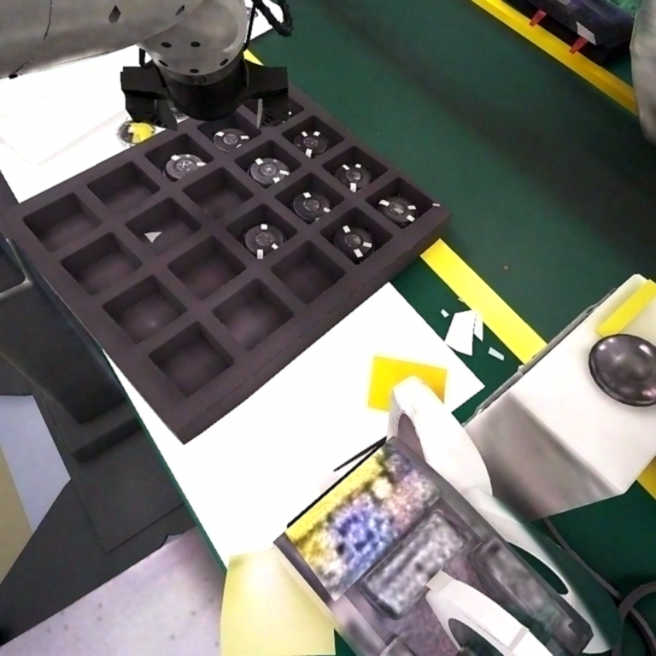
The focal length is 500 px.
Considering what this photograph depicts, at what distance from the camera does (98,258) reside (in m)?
0.553

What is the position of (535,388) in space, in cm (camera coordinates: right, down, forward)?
(12.5, 3.6, 30.0)

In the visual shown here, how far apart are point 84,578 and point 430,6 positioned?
4.418 feet

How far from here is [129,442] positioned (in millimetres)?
1231

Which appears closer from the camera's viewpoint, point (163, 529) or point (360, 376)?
point (360, 376)

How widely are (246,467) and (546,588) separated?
0.262m

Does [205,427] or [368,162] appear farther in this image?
[368,162]

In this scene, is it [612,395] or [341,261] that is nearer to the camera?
[612,395]

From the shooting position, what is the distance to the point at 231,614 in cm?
40.2

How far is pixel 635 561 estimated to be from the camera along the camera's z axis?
441 mm

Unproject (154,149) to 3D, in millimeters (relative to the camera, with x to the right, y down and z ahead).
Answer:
(-213, -219, 607)

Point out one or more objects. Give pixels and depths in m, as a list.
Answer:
- tape dispenser [395,573]: 0.310 m
- dark compartment tray [89,227]: 0.577 m
- white sheet [301,417]: 0.489 m
- round metallic disc [635,381]: 0.294 m

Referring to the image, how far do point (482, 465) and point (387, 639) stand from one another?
5.12 inches

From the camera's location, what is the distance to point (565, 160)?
0.708 metres

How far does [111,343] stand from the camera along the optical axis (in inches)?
18.69

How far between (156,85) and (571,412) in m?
0.426

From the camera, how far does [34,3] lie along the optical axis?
0.556ft

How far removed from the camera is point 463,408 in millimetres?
504
